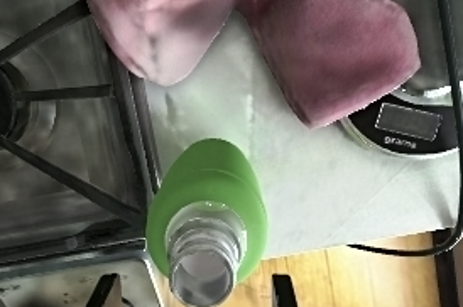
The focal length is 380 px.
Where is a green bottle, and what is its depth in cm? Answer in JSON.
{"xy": [190, 226], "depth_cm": 17.2}
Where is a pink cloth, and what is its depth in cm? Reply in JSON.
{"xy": [144, 2], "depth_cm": 26.7}
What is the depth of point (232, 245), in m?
0.167
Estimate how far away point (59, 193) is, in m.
0.381
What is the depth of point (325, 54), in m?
0.291
